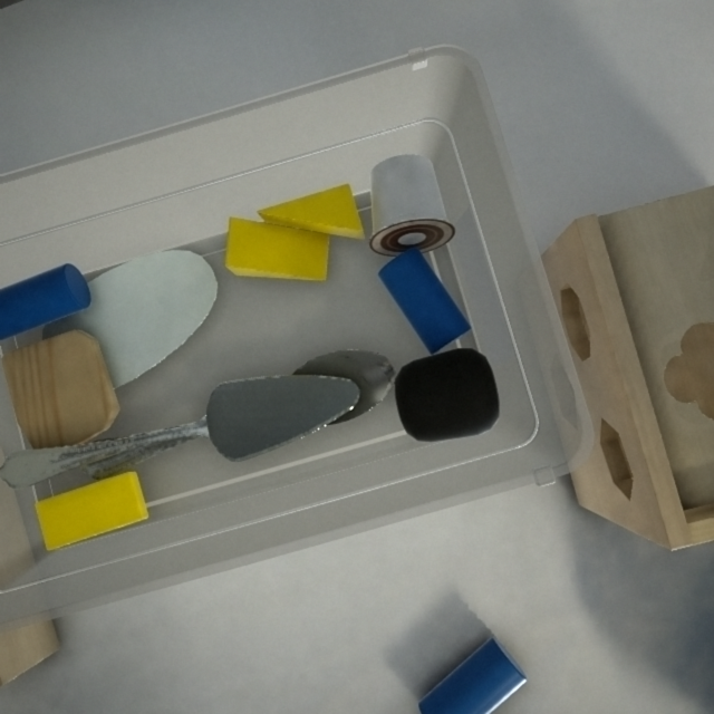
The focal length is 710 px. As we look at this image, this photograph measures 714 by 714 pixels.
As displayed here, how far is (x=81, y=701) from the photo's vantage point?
430 millimetres

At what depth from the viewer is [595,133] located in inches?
17.41

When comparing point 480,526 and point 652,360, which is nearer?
point 652,360

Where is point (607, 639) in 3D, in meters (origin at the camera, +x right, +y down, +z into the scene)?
(0.147, 0.166, 0.419)

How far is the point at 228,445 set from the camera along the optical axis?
1.363ft

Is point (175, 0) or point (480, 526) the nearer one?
point (480, 526)

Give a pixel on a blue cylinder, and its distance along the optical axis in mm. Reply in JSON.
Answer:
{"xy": [428, 293], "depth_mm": 404}

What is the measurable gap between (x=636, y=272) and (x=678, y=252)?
0.065 feet

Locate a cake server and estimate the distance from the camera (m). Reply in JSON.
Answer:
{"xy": [234, 428], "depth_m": 0.417}

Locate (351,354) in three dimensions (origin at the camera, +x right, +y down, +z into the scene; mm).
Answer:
(-3, -2, 420)

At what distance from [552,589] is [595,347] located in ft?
0.587

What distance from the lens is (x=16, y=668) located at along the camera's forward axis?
38.5 centimetres

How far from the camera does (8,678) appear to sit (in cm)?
37.6

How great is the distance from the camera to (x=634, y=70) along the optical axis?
44.4 cm

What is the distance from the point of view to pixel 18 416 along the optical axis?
0.428m

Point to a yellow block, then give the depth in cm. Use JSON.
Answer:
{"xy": [92, 518], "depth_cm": 41.5}

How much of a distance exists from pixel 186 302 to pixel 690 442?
0.288m

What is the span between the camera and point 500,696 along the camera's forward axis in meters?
0.394

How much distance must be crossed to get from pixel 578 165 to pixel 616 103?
4.6 cm

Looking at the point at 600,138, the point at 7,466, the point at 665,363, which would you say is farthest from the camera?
the point at 600,138
